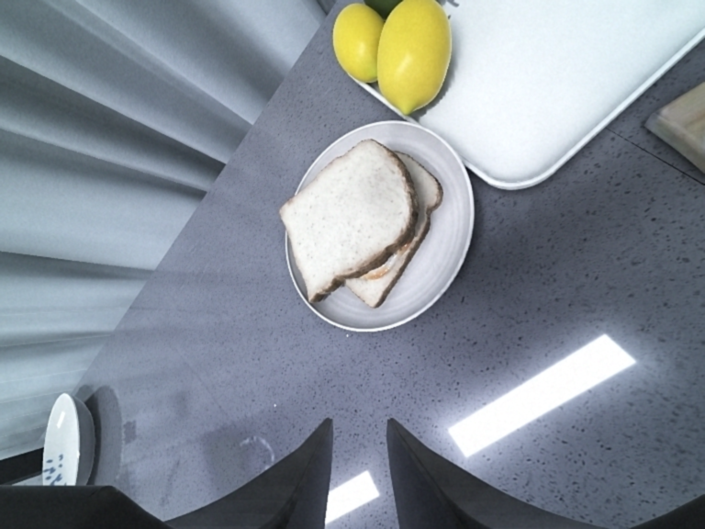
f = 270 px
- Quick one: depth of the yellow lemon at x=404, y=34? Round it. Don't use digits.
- twenty-one centimetres
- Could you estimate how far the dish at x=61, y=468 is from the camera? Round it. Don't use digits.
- sixty-five centimetres
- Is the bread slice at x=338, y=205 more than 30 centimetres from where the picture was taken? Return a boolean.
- false
